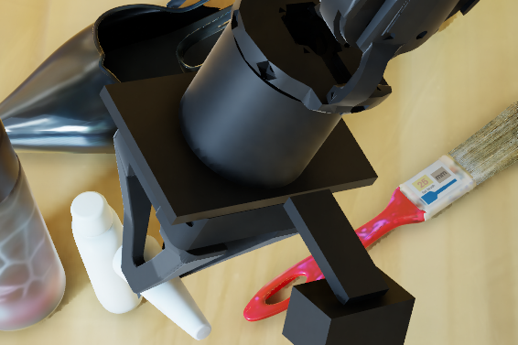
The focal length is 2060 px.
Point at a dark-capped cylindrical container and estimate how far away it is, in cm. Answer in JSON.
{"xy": [16, 287], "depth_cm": 97.5}
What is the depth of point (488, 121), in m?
1.03
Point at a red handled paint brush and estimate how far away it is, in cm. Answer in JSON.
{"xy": [464, 174], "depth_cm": 99.9}
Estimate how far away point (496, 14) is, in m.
1.07
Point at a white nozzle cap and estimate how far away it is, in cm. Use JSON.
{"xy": [178, 296], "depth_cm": 87.9}
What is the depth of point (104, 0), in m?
1.14
